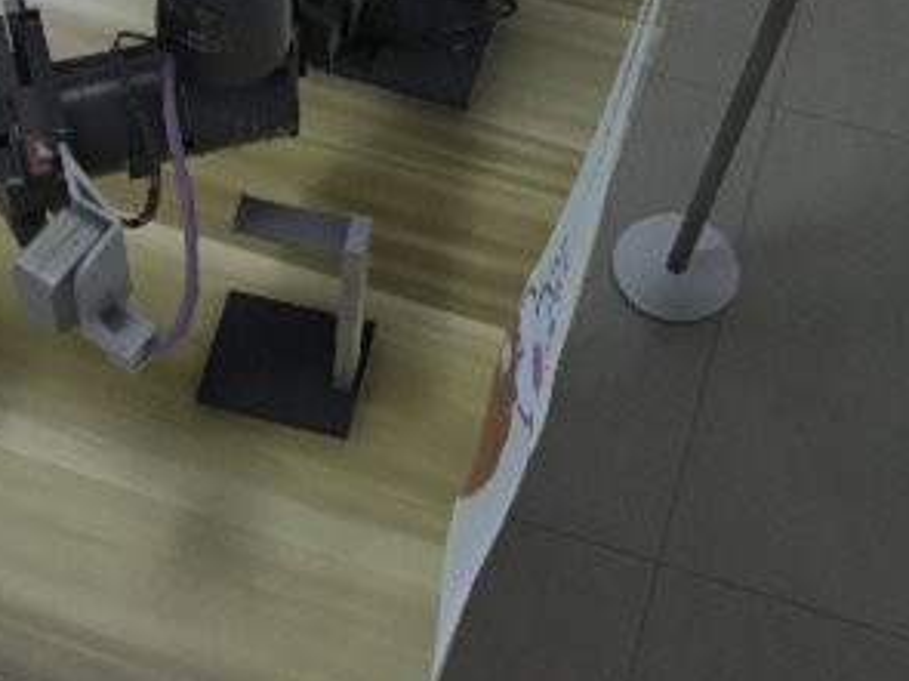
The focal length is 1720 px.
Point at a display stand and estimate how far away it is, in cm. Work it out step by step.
Position in the image: (315, 368)
Endpoints: (225, 300), (375, 332)
Size in pixels = √((375 - 225)² + (332 - 300)²) = 153 px
True size ≈ 9.0 cm
Depth = focal length · true size / size in pixels = 1720 · 9.0 / 153 = 101.2 cm
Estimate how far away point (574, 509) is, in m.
1.77
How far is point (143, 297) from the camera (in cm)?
102.3
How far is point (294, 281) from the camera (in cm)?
102.8
